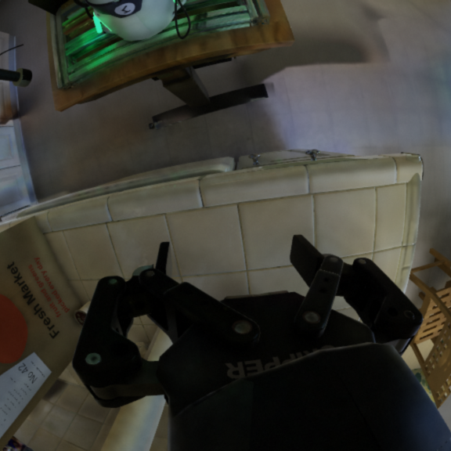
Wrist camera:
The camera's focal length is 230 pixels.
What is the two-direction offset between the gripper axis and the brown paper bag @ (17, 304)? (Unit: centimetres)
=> Left 34.8 cm / down 17.9 cm
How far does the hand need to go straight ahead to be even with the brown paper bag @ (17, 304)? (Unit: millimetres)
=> 107 mm
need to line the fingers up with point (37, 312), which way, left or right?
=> Left
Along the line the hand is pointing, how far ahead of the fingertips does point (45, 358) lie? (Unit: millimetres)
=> 72 mm
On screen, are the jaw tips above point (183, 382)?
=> Yes
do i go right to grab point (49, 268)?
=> No
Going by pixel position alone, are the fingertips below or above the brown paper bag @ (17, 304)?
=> Above
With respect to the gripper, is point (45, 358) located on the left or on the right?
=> Left
